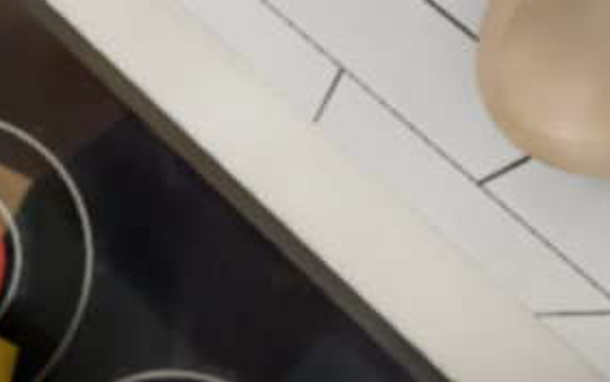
Find the distance between the point at (398, 148) and the camera. Use inches.
Answer: It's roughly 6.0 inches from the lens.
How far off is the point at (550, 248) from whoever took this picture? Use inches.
Answer: Looks like 5.4 inches.
What is the distance between the camera and the point at (378, 365)? Use inches.
Answer: It's roughly 5.9 inches from the lens.
From where the camera sits, does the point at (404, 309) lie nearer than the point at (133, 311)? Answer yes or no.
Answer: no
Find the depth of the point at (168, 224). Use inches.
Answer: The point at (168, 224) sits about 5.9 inches away.
